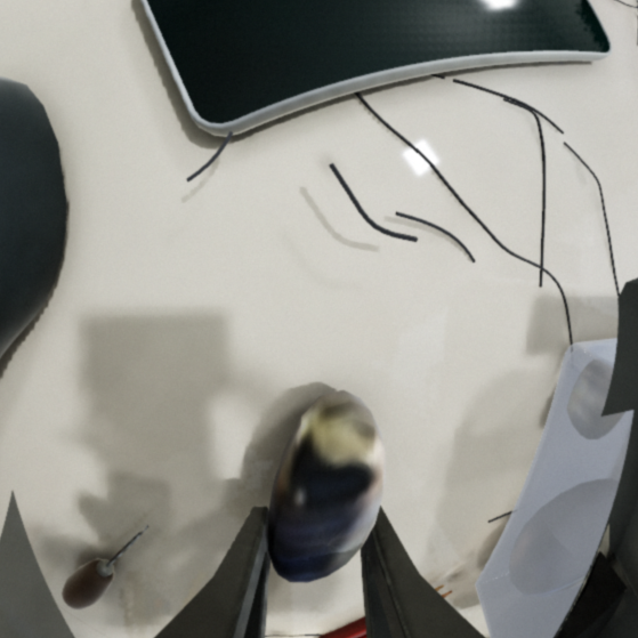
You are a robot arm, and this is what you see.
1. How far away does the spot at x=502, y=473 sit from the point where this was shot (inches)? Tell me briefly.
That's 5.0 in.
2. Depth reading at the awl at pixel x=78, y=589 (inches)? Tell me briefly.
It's 4.4 in away.
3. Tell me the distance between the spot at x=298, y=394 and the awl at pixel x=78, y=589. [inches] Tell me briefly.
Estimated: 7.3 in.
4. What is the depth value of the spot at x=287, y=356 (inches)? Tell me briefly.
Roughly 4.0 in.
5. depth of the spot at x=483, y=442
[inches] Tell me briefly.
The camera is 4.7 in from the spot at x=483, y=442.
